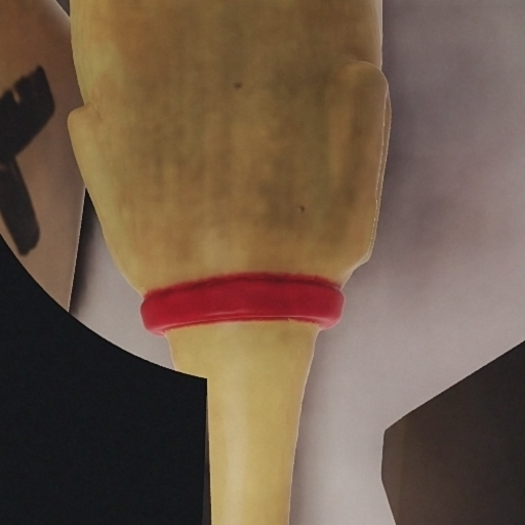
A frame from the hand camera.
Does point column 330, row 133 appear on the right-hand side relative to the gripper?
Yes
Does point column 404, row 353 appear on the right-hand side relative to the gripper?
Yes
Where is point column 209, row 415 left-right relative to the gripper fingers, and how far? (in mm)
5 millimeters to the left
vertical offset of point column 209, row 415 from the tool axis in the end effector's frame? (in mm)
3 millimeters up
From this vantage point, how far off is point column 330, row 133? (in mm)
120 millimeters
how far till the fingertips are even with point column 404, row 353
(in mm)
49 millimeters
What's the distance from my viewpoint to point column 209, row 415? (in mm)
118 millimeters
